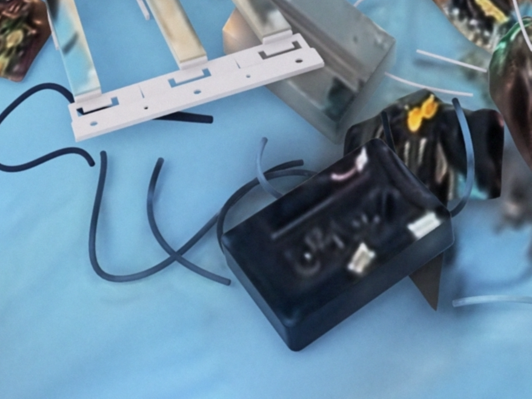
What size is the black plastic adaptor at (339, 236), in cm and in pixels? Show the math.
Actual size ≈ 11.8 cm
Edge pixels: (252, 298), (421, 180)
Size in pixels = sqrt((421 - 252)^2 + (298 - 180)^2) = 206 px
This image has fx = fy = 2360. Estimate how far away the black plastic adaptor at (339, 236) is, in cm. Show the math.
Distance = focal length * actual size / size in pixels = 2360 * 11.8 / 206 = 135.2 cm
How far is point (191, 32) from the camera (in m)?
1.445
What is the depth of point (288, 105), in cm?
144.0
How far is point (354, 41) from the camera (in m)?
1.451
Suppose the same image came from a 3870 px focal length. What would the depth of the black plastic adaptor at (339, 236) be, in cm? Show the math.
Distance = focal length * actual size / size in pixels = 3870 * 11.8 / 206 = 221.7 cm
